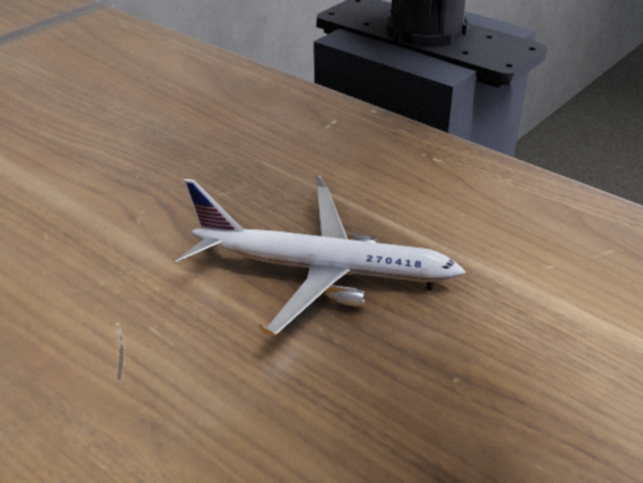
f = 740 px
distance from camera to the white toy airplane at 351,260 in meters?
Somewhere near 0.374 m.
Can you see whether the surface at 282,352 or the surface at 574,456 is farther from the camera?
The surface at 282,352, it's more distant.
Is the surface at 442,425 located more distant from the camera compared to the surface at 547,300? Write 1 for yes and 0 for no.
0
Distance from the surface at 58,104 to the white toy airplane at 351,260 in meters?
Just about 0.295 m.
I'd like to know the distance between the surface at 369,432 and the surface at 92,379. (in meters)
Approximately 0.129 m.
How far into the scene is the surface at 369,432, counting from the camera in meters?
0.314 m from the camera.
